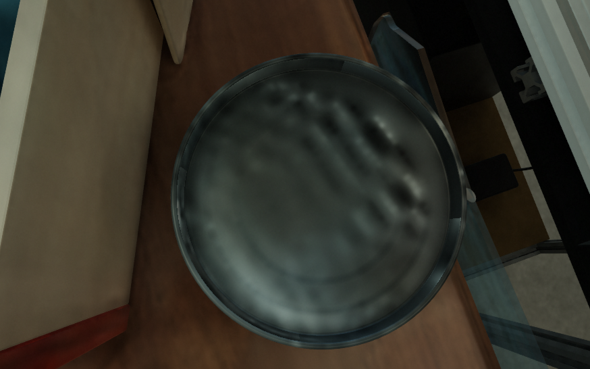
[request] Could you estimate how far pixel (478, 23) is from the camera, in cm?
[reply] 23.3
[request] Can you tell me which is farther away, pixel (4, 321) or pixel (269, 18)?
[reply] pixel (269, 18)
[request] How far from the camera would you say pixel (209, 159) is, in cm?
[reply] 8.9
